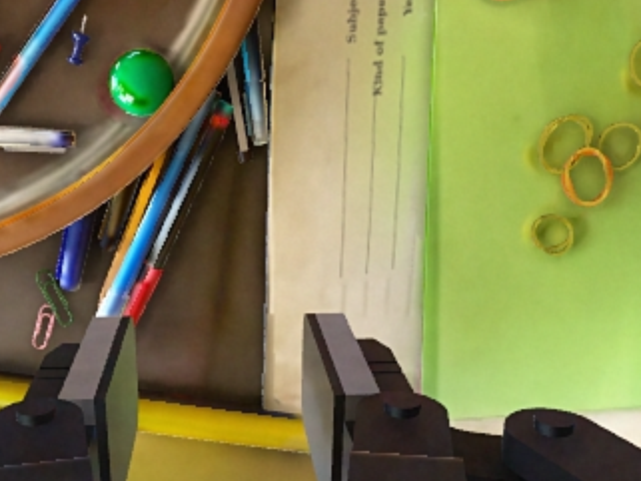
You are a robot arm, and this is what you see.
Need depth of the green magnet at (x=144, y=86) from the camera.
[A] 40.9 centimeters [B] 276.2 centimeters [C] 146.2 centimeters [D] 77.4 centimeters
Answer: A
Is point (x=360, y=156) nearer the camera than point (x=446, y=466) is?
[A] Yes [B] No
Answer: B
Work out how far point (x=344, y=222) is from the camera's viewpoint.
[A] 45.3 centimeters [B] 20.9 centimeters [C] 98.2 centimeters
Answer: A
